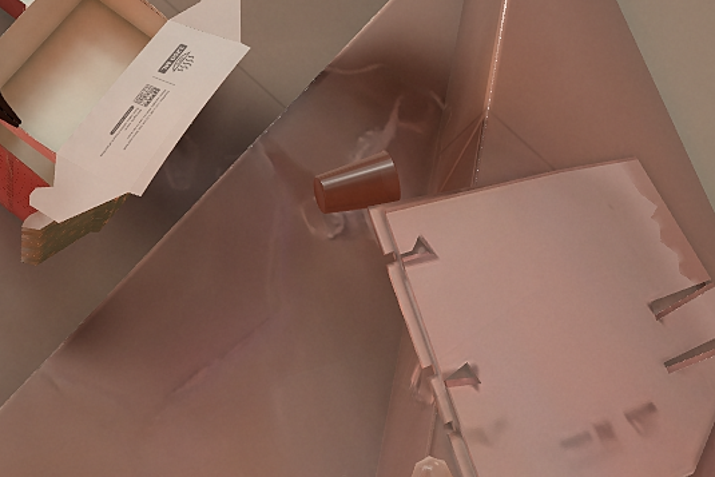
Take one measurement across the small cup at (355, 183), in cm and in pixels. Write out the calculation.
Physical size ~ 9.8 cm
Edge pixels: (314, 194), (397, 173)
Size in the image = sqrt((397 - 314)**2 + (194 - 173)**2) = 86 px
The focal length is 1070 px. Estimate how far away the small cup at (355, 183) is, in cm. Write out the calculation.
Depth = focal length * physical size / size in the image = 1070 * 9.8 / 86 = 121.9 cm
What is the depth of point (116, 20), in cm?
113.6
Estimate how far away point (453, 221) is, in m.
1.08
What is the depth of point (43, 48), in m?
1.12
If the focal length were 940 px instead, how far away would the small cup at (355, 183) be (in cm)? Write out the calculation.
Depth = focal length * physical size / size in the image = 940 * 9.8 / 86 = 107.1 cm
